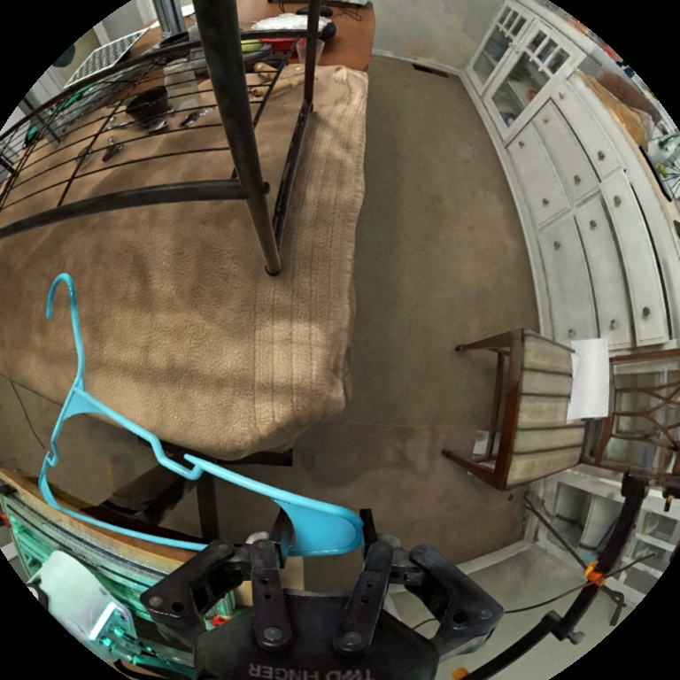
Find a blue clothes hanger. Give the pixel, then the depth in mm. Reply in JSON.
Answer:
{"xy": [308, 517], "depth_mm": 130}

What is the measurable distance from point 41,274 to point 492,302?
4.992 feet

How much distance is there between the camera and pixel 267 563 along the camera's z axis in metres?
0.090

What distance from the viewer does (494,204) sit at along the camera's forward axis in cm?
124.9

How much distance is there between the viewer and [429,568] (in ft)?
0.280

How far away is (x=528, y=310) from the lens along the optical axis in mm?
1191

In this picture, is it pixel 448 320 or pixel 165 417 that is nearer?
pixel 165 417

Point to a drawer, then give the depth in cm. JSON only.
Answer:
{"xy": [571, 280], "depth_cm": 95.2}

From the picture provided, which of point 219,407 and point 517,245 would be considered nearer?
point 219,407

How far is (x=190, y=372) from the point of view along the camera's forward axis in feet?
0.841

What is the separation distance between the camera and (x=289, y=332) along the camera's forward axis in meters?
0.275

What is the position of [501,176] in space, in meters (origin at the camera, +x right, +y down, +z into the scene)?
(1.008, -1.019, 1.295)

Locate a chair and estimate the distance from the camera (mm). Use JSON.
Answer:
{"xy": [555, 447], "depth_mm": 645}

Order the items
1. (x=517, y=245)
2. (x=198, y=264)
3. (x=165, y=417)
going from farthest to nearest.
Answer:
1. (x=517, y=245)
2. (x=198, y=264)
3. (x=165, y=417)

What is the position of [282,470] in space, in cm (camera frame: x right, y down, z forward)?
(-22.2, 50.7, 96.9)

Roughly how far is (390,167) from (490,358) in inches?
41.40

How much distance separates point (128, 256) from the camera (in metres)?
0.266

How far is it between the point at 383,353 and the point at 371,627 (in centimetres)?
102.9

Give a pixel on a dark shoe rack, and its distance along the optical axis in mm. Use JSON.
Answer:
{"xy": [225, 80], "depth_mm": 63}

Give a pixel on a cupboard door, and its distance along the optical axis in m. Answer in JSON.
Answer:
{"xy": [536, 99], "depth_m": 0.840}

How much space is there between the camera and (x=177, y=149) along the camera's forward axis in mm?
286

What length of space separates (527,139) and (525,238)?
63.2cm
